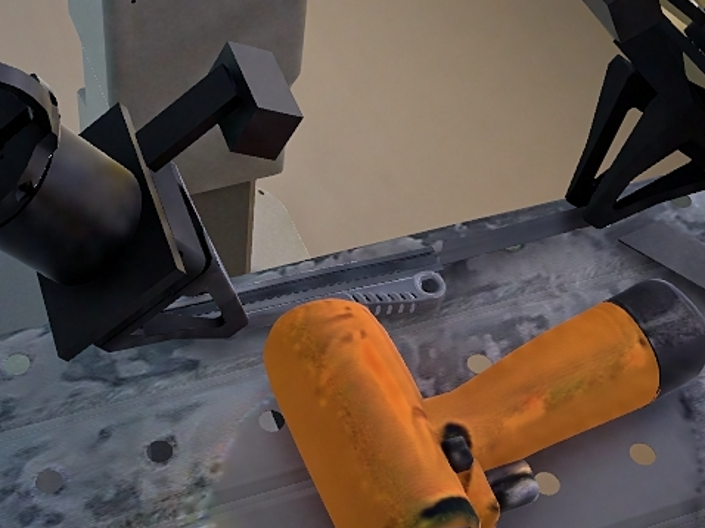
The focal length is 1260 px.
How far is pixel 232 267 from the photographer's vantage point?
1367 millimetres

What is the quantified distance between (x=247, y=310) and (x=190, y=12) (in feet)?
1.683

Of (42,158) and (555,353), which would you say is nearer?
(42,158)

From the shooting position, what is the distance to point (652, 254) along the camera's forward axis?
67.0 centimetres

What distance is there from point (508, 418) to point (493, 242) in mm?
134

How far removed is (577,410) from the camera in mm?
560

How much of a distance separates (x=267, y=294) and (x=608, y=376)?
169mm

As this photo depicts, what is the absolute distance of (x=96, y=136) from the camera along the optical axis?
55.6 cm

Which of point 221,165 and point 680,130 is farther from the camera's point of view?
point 221,165

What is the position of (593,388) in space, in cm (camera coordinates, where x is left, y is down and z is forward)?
(-10.6, 5.5, 56.3)

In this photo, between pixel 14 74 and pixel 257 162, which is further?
pixel 257 162

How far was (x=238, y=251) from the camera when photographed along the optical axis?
1.350m

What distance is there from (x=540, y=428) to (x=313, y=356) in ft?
0.340

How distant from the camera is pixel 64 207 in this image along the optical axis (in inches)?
19.16

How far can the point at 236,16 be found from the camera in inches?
42.64

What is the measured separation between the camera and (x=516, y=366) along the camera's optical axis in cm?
56.5

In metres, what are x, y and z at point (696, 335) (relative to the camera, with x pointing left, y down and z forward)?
(-0.157, 0.033, 0.587)
